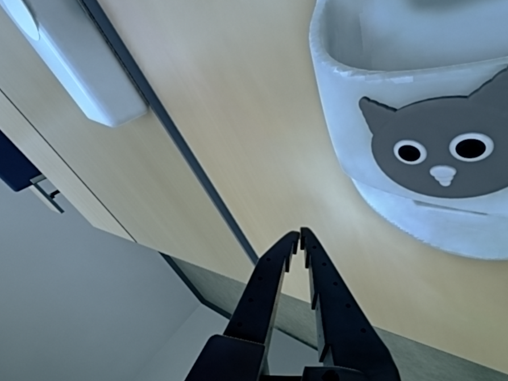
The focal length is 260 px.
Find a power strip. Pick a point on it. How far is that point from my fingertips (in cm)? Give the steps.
Where the fingertips would meet: at (269, 227), depth ≈ 13.8 cm
Power strip: at (48, 6), depth ≈ 19.9 cm
Forward = object depth - fingertip depth = 19.9 - 13.8 = 6.1 cm
Right of the fingertips ≈ -17.3 cm
Down from the fingertips ≈ -16.3 cm
Straight-line distance = sqrt(forward^2 + right^2 + down^2) = sqrt(6.1^2 + (-17.3)^2 + (-16.3)^2) = 24.5 cm
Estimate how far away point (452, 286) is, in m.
0.19
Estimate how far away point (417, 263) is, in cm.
19.1
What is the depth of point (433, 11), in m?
0.09
